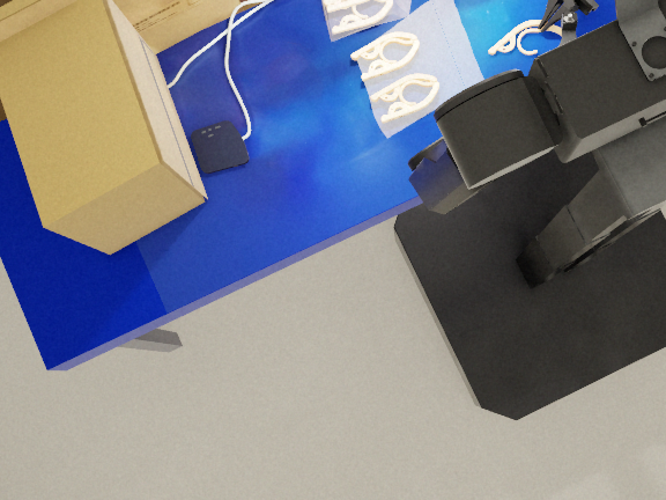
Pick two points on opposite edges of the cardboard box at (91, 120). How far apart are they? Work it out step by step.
Actual span ≈ 42.0 cm
Opposite edges: (53, 12), (135, 240)
Span in pixels = √((135 - 53)² + (240 - 12)²) = 242 px
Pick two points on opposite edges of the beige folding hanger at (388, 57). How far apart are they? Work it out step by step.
Actual span ≈ 6.8 cm
Opposite edges: (379, 38), (395, 69)
Span in pixels = √((395 - 379)² + (69 - 38)²) = 35 px
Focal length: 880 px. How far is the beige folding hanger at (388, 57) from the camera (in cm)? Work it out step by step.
Distance from the camera = focal length × actual span / span in pixels = 880 × 6.8 / 35 = 171.0 cm
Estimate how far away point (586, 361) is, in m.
2.093
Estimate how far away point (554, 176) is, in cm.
215.9
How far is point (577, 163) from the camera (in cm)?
216.3
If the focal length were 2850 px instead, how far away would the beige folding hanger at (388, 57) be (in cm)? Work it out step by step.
Distance from the camera = focal length × actual span / span in pixels = 2850 × 6.8 / 35 = 553.7 cm
